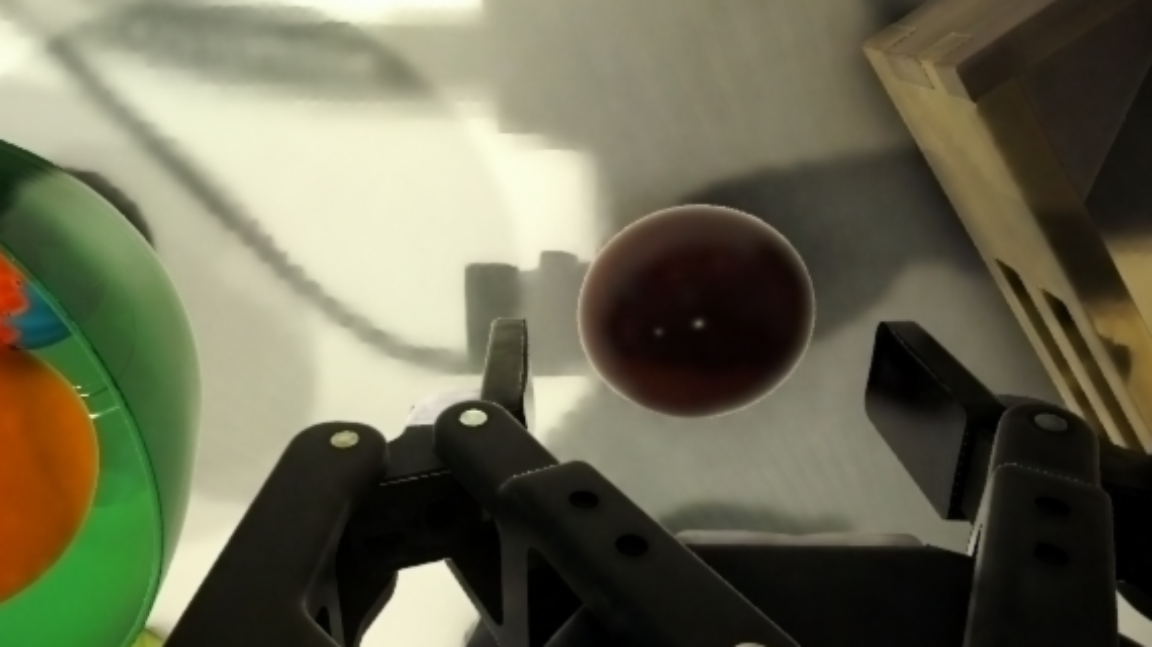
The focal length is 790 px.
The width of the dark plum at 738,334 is 54 mm.
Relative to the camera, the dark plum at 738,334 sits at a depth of 171 mm.
